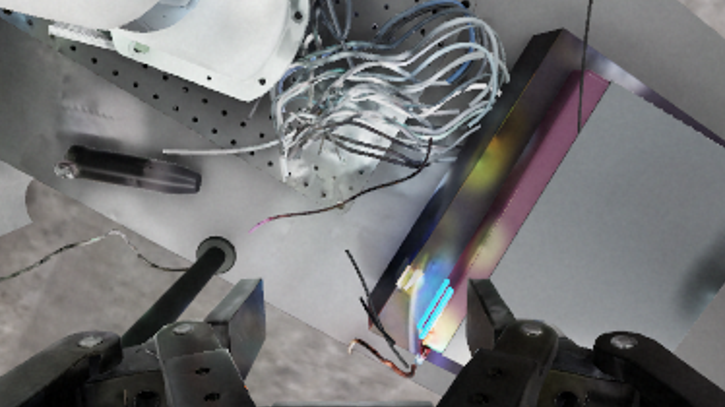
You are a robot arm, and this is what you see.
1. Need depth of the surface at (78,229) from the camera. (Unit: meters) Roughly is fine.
The camera is 1.47 meters from the surface at (78,229).
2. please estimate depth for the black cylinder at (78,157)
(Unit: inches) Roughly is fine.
Estimated at 23 inches.
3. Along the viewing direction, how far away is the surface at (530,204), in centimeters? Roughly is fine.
About 52 centimeters from the camera.
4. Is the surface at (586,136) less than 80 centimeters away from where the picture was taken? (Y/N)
Y
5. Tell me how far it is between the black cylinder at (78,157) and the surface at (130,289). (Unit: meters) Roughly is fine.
Close to 1.04 meters.
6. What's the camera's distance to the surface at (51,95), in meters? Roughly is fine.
It's roughly 0.62 meters from the lens.
